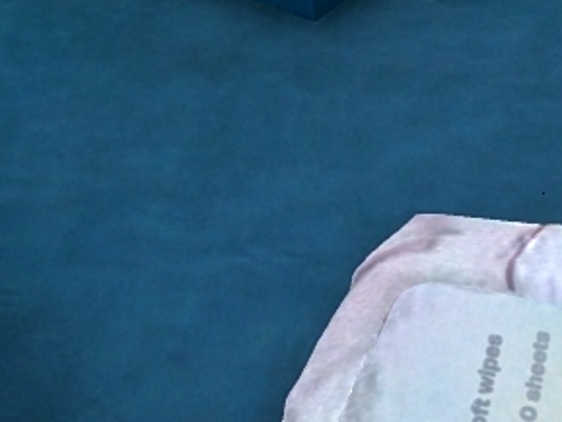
Give the depth of the surface at 35,191 relative to the camera. [mm]
Answer:
Approx. 468mm
Compare the surface at 2,197 with the surface at 351,341: which one is closer to the camera?
Answer:
The surface at 351,341
Depth to the surface at 465,10, please. [mm]
Answer:
Approx. 537mm
camera distance: the surface at 426,376 less than the surface at 47,133?
Answer:
Yes
At what distance from the camera does the surface at 349,240 appear, in mm?
Answer:
Approx. 432mm
Find the distance between the surface at 47,133 and the surface at 349,240. [mm]
Answer:
Approx. 132mm
